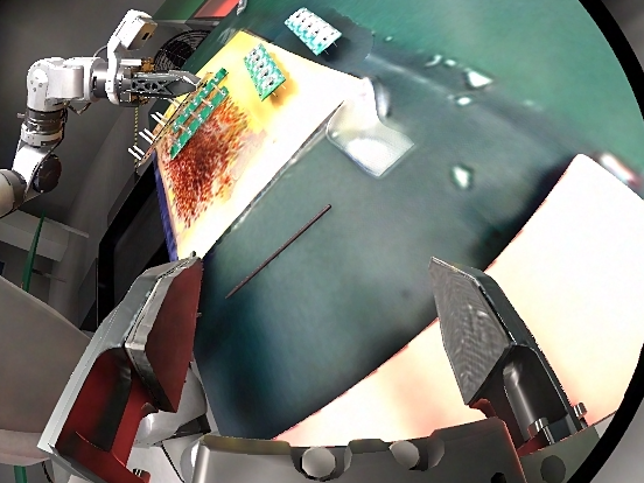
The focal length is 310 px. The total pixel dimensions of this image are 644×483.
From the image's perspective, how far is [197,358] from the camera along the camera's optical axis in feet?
1.043

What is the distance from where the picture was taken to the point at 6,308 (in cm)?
18.6

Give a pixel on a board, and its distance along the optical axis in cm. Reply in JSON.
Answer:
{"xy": [165, 127], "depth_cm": 32.7}

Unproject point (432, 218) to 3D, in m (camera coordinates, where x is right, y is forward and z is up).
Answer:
(0.082, 0.224, 0.016)

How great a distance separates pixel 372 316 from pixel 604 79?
275mm

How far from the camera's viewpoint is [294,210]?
30.4 cm

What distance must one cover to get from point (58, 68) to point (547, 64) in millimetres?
522

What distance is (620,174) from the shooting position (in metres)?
0.145

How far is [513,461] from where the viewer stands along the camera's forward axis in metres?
0.024

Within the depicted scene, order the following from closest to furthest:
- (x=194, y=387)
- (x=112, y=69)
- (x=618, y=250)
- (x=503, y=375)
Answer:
(x=503, y=375), (x=618, y=250), (x=112, y=69), (x=194, y=387)

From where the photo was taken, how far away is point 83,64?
0.257 metres

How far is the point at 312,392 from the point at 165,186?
432mm

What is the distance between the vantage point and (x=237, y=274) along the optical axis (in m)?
0.322

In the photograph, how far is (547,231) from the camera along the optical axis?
0.163m

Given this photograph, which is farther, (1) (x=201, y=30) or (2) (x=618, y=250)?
(1) (x=201, y=30)

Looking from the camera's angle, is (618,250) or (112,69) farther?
(112,69)

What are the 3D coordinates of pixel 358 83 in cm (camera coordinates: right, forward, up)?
(4.3, 30.5, 16.7)

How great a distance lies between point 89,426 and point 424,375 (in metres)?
0.185
